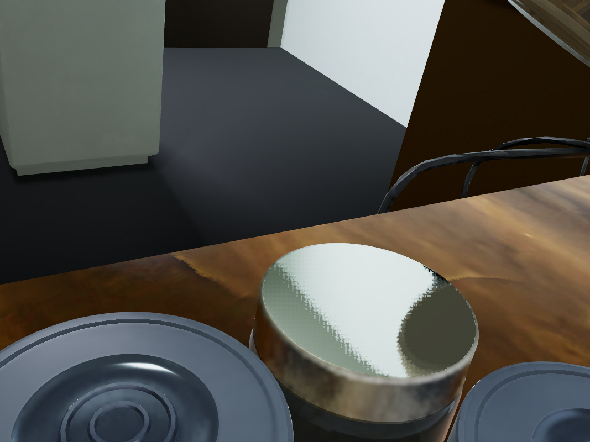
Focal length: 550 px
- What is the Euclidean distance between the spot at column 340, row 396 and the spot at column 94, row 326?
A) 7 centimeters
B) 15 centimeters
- A
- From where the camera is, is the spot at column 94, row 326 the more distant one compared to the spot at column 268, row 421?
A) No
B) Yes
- B
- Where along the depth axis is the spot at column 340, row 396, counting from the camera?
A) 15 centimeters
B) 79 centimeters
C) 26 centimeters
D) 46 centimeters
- A
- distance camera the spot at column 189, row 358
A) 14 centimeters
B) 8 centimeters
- A
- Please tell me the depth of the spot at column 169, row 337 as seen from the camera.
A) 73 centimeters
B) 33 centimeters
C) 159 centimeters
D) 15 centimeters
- D
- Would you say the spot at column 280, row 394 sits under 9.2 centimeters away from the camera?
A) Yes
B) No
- B
